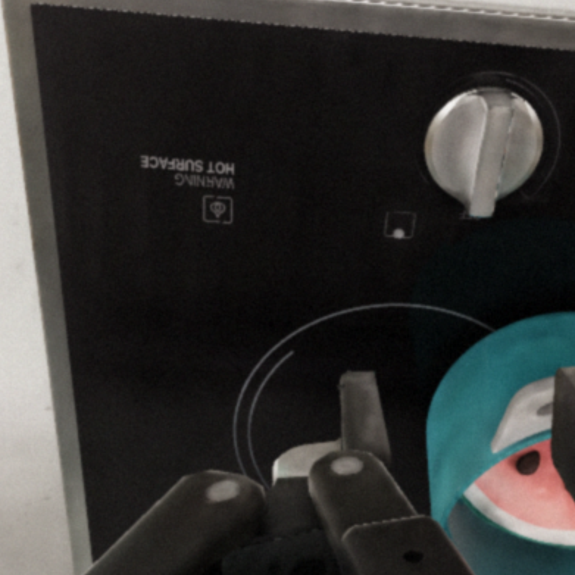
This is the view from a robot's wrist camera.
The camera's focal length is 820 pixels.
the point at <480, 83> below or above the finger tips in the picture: above
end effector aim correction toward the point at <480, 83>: 26 mm to the right / 58 mm up
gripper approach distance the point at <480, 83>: 137 mm
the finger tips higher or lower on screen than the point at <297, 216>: lower
